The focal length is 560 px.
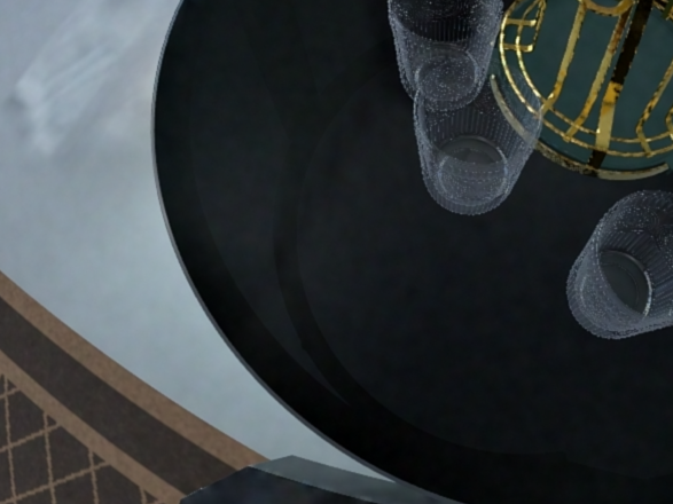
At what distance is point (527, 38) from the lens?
17.06 inches

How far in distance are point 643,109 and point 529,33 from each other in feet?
0.388

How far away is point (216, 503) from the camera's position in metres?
0.549

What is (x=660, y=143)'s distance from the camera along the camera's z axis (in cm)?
38.9

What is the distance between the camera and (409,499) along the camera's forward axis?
594 millimetres

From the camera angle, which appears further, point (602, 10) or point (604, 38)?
point (604, 38)

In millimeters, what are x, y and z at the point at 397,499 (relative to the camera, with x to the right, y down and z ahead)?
(61, 273, 577)

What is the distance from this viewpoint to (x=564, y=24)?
43.3 cm

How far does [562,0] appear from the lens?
44.0 centimetres

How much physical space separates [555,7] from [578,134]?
13.2cm

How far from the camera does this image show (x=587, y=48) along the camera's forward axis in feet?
1.387

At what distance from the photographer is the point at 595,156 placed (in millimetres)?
371

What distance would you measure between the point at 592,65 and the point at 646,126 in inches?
2.75

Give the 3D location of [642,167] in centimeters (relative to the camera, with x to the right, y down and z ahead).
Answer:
(23.0, -5.9, 37.7)

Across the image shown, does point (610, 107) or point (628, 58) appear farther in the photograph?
point (610, 107)

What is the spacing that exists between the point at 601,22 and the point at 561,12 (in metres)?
0.038

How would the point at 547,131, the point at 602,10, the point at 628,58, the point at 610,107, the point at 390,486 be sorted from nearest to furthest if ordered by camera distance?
1. the point at 602,10
2. the point at 628,58
3. the point at 610,107
4. the point at 547,131
5. the point at 390,486

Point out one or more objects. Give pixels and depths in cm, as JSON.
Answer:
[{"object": "gold cup stand", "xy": [586, 45], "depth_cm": 42.4}, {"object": "clear glass", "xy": [632, 280], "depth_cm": 35.9}]
